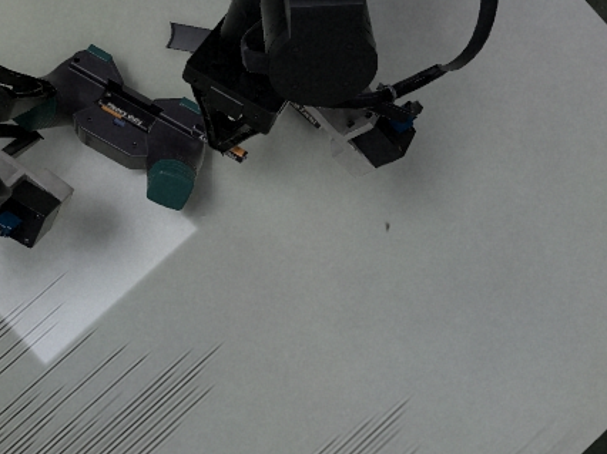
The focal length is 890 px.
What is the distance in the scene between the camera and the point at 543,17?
30.30 inches

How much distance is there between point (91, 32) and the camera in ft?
2.42

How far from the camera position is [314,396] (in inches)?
29.02

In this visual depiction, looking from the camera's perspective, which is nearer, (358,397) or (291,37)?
(291,37)

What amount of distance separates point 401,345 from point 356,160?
22.0 cm

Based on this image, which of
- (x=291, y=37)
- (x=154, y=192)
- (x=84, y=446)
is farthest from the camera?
(x=84, y=446)

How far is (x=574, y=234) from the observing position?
76.2 cm

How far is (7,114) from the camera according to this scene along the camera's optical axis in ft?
1.97

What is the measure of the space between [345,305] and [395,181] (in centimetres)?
11.3

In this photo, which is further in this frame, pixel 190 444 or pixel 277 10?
pixel 190 444

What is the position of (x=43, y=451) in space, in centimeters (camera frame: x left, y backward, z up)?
(21.1, -71.7, -18.2)

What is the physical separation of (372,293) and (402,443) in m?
0.13

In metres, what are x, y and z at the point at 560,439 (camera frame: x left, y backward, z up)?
(-0.216, -0.752, -0.178)

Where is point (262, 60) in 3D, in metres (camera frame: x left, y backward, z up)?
(0.021, -0.450, 0.085)

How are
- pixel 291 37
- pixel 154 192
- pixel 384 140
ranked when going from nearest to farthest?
pixel 291 37, pixel 384 140, pixel 154 192

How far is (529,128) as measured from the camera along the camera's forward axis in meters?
0.76

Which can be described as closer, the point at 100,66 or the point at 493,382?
the point at 100,66

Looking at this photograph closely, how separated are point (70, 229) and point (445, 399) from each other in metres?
0.34

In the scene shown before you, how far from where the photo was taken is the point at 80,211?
0.73m

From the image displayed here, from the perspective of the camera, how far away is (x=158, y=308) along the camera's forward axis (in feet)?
2.40

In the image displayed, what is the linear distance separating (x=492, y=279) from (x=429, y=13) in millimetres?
234

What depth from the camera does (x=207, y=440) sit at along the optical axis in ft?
2.39

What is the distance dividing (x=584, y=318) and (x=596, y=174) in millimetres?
124
